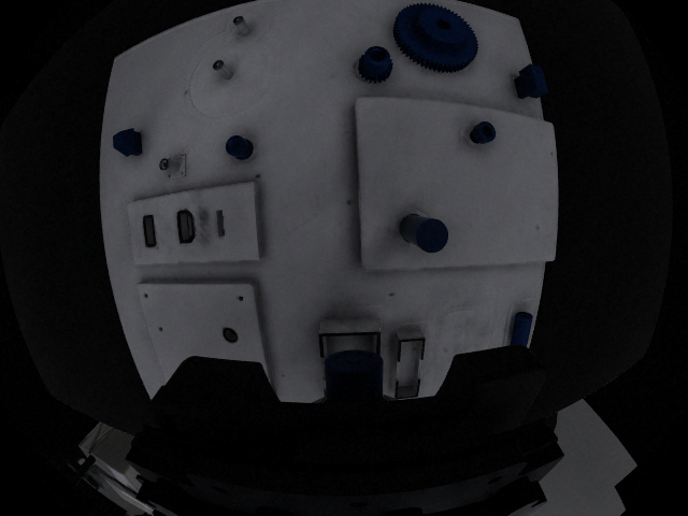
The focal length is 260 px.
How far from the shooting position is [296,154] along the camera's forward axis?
0.15 meters

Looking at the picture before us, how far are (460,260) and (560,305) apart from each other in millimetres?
139

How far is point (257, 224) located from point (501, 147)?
0.17m

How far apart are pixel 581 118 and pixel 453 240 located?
0.20m

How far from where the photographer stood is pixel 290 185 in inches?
6.26

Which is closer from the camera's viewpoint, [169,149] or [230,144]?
[230,144]

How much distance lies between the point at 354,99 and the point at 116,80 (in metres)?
0.23

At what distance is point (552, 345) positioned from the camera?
0.19 meters

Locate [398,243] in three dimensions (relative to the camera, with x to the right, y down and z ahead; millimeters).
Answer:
(32, -9, 152)

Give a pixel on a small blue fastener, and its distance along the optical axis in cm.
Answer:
[481, 134], 12.4 cm

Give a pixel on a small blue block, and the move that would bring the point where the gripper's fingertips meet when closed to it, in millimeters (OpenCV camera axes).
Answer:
(125, 142), offset (-166, -173, -13)

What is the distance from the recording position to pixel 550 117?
0.486 ft

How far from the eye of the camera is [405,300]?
0.17 m

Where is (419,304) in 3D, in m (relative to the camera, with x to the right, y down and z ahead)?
(0.053, 0.033, 0.175)

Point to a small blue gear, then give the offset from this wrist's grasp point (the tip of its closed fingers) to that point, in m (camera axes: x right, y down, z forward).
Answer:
[378, 56], offset (0.017, -0.215, -0.015)

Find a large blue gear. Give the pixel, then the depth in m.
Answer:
(455, 43), 0.119 m

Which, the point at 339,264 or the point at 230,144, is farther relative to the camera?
the point at 339,264

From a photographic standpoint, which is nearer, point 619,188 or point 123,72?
point 123,72

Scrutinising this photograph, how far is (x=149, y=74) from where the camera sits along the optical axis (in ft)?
0.45

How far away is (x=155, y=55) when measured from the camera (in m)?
0.13

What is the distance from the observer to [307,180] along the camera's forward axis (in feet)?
0.52

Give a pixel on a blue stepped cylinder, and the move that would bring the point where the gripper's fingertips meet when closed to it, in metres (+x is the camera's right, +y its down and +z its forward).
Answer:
(239, 144), offset (-0.070, -0.158, -0.002)
